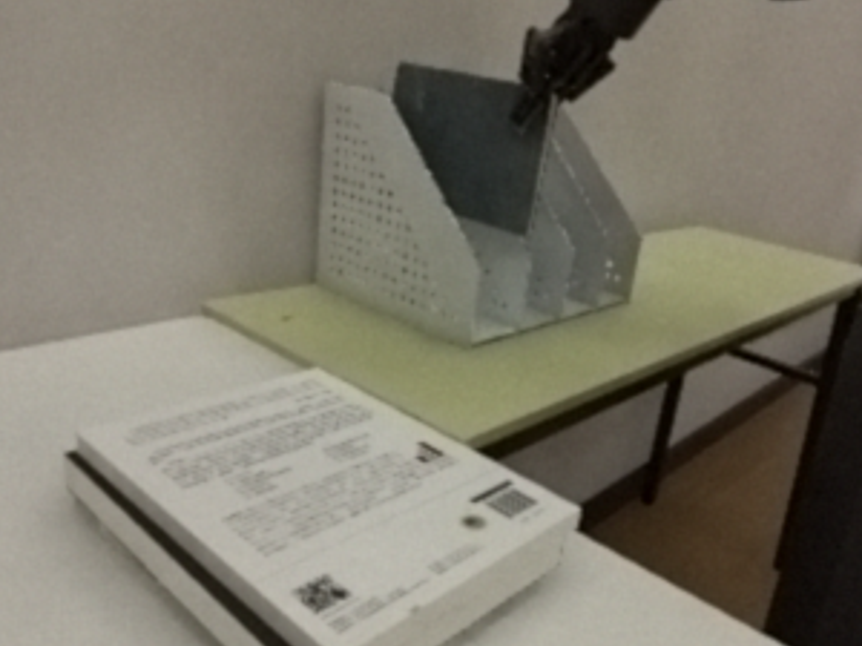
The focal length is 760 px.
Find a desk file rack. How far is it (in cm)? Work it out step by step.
Location: (576, 222)
Edge pixels: (319, 206), (640, 242)
Size in pixels = sqrt((640 - 319)**2 + (242 - 206)**2) = 323 px
Physical size ~ 41.9 cm
Distance = focal length * physical size / size in pixels = 760 * 41.9 / 323 = 98.6 cm
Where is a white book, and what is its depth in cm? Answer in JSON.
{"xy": [386, 535], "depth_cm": 41.1}
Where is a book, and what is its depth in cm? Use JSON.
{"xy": [208, 595], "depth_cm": 37.4}
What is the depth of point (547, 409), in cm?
68.5
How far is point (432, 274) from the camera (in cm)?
80.0
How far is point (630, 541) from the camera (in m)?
1.761
